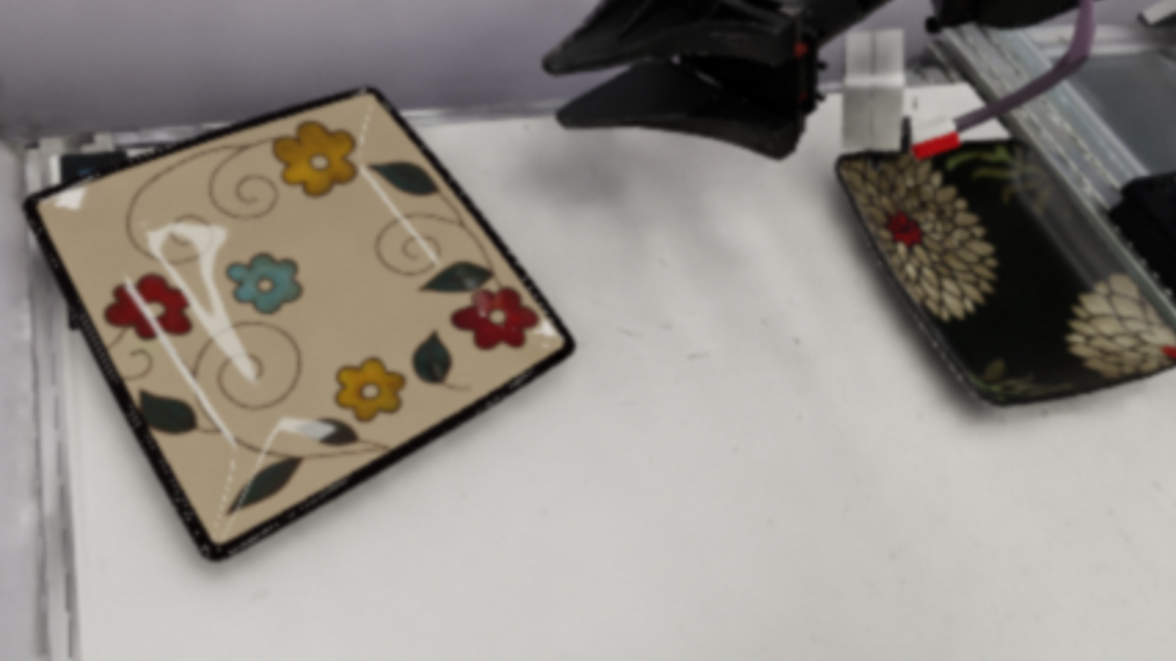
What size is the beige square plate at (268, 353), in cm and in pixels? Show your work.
Actual span ≈ 21.7 cm
Edge pixels: (108, 388), (465, 190)
Span in the image = √((465 - 108)² + (388 - 190)²) = 408 px
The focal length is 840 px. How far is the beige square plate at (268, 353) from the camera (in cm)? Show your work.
Depth = focal length · actual span / span in the image = 840 · 21.7 / 408 = 44.7 cm
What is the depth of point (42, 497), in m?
0.40
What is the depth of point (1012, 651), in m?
0.43
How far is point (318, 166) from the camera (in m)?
0.49
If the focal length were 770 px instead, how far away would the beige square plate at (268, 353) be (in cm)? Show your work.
Depth = focal length · actual span / span in the image = 770 · 21.7 / 408 = 41.0 cm
